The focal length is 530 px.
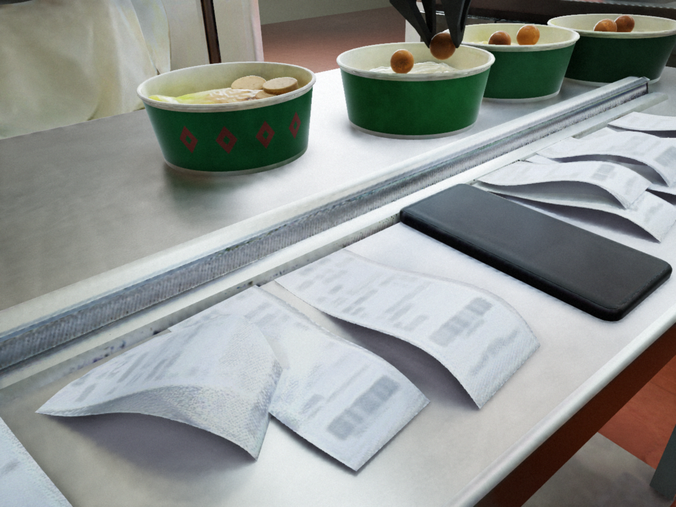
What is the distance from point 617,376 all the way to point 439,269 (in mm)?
115

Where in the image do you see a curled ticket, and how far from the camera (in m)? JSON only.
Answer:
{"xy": [339, 377], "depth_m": 0.245}

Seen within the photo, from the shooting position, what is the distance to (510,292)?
1.007ft

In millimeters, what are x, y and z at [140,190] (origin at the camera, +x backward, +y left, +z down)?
(-448, 167, -53)

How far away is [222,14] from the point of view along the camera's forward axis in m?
1.866

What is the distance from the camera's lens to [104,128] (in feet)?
1.967

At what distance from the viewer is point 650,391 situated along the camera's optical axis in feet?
4.033

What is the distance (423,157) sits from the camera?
441mm

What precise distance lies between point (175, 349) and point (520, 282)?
0.651 ft

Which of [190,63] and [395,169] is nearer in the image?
[395,169]

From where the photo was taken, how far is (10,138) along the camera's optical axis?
578mm

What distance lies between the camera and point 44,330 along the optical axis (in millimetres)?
272

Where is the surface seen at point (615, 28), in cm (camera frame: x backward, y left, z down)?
(-67.4, -35.2, -28.5)

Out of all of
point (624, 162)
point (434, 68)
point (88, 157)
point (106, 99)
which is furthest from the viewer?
point (106, 99)

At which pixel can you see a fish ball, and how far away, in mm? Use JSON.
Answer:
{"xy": [441, 48], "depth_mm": 528}

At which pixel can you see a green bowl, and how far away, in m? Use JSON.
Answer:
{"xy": [413, 105], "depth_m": 0.509}

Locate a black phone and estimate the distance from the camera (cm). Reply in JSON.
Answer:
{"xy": [481, 227], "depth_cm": 35.8}

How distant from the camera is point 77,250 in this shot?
1.197 feet

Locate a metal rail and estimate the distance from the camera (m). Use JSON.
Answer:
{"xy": [199, 282], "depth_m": 0.320}

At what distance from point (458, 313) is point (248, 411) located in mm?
112

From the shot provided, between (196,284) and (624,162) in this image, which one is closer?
(196,284)

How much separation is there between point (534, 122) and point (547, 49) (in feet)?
0.468
